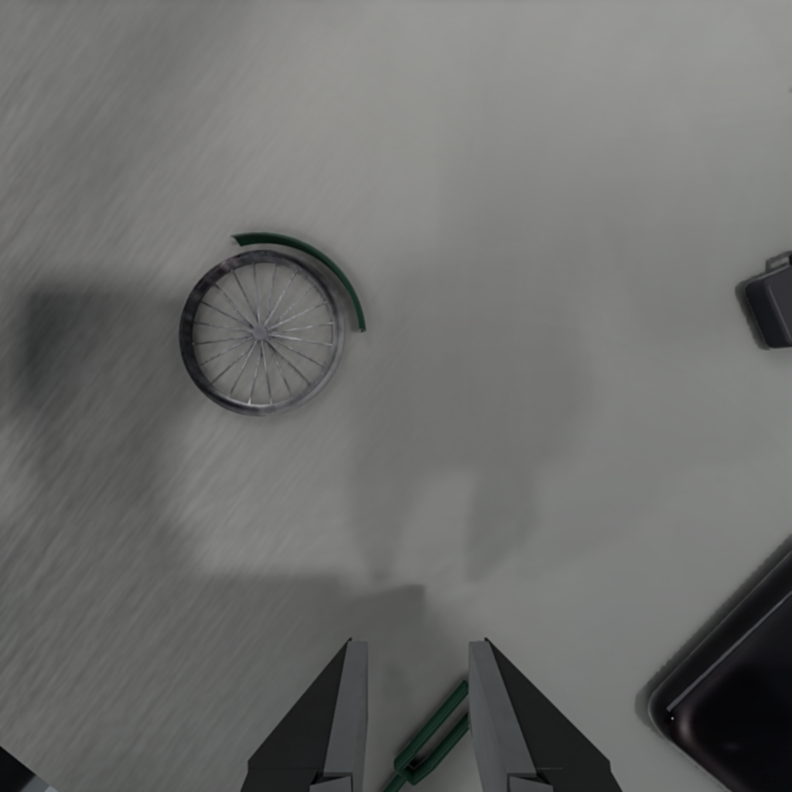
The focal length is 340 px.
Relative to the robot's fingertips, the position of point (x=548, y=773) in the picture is lower.
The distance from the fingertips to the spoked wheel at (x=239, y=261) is 162 mm.
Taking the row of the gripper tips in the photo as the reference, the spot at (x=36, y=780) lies below it.
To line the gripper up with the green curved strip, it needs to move 55 mm to the left.
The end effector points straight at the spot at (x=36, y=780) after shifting 276 mm to the left and 203 mm down.
